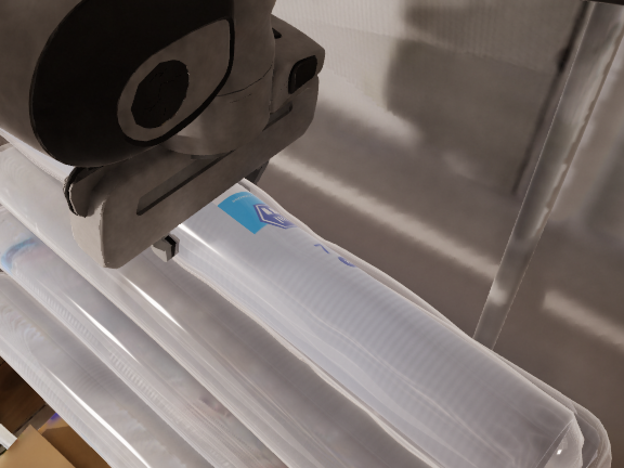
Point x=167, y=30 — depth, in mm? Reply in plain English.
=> The estimated depth of point x=167, y=30 from the camera is 250 mm.
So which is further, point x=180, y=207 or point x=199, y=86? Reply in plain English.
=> Of the two, point x=180, y=207 and point x=199, y=86, the farther is point x=180, y=207.
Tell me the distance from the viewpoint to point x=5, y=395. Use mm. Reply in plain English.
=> From the viewpoint of this photo, point x=5, y=395 is 1438 mm away.
